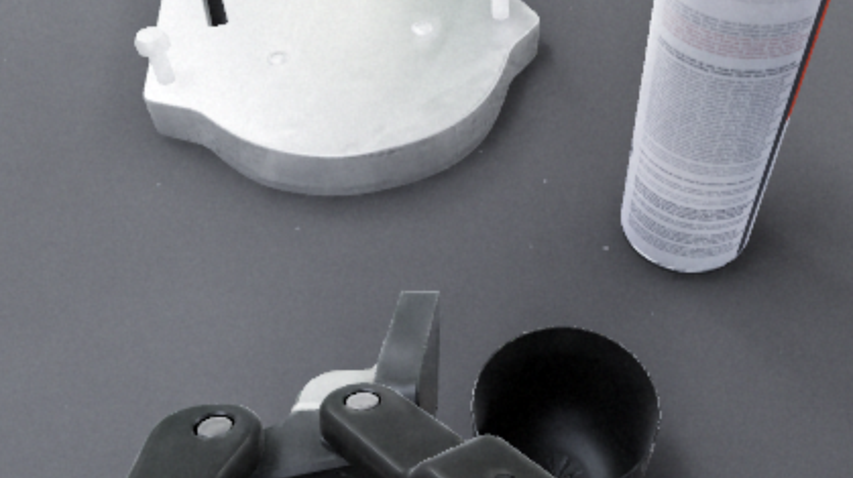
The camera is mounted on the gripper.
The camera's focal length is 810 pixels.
Say how far the tool tip is from the spot at pixel [131, 137]. Answer in a sentence.
The fingertips are 29.2 cm from the spot at pixel [131, 137].
